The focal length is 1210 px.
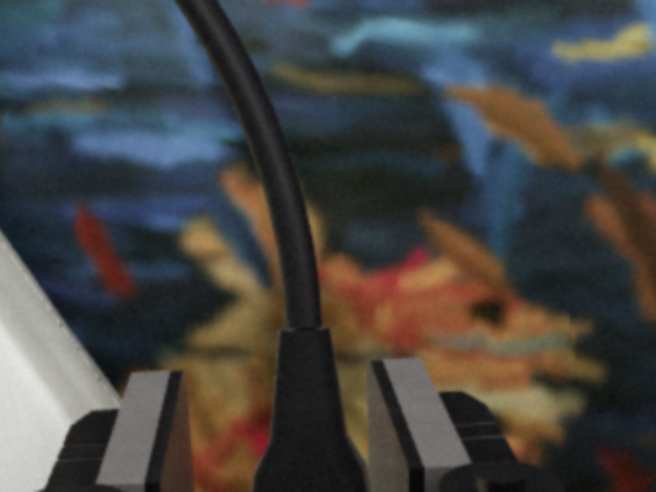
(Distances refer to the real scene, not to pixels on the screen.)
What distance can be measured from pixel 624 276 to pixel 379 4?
57 mm

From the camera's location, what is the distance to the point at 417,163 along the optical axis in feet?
0.636

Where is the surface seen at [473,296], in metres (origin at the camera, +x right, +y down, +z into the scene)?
(0.023, 0.008, 0.193)

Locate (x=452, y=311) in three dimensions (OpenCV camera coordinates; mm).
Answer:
(20, 10, 193)

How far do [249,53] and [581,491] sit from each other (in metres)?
0.087

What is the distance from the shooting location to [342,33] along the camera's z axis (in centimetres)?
19.5

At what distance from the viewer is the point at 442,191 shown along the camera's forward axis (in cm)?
19.3

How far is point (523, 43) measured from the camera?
0.191 metres

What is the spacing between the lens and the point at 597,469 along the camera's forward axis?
0.624 ft

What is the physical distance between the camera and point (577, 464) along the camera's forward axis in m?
0.191

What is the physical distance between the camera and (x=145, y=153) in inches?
7.61

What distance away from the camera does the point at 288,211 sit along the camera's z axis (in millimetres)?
188

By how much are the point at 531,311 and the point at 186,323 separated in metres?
0.055

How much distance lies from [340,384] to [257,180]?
35mm
